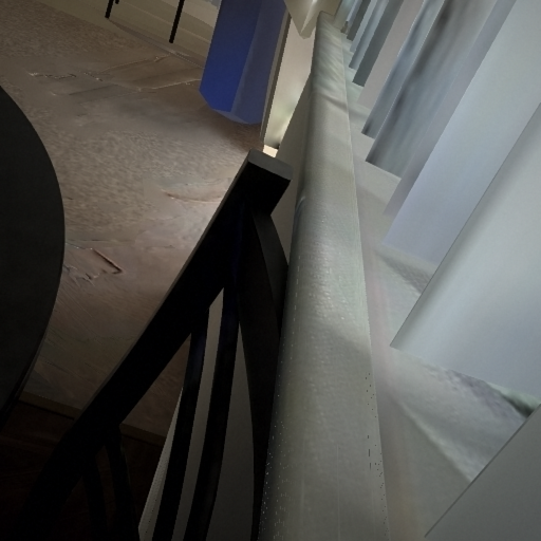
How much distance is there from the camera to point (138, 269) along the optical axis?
1709 millimetres

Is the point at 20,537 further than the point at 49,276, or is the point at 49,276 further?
the point at 20,537

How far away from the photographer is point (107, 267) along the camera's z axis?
1.662 m

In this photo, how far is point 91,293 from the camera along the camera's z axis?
1552mm

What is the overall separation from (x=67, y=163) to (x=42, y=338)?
1.823m

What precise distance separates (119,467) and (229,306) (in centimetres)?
14.5

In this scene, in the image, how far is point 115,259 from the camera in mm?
1708

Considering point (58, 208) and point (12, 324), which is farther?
point (58, 208)

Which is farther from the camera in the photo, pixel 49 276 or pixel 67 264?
pixel 67 264

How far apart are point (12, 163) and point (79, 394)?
866mm

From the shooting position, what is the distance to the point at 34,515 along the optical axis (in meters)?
0.511

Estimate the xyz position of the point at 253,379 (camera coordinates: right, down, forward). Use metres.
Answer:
(-0.009, 0.055, 0.296)

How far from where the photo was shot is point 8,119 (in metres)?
0.571

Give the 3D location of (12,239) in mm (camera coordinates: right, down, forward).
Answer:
(-189, -23, 430)

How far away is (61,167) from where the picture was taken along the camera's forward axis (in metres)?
2.013

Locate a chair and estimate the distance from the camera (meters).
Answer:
[253,264], 0.329 meters

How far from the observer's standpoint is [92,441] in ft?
1.521

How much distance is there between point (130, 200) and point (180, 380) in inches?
32.29
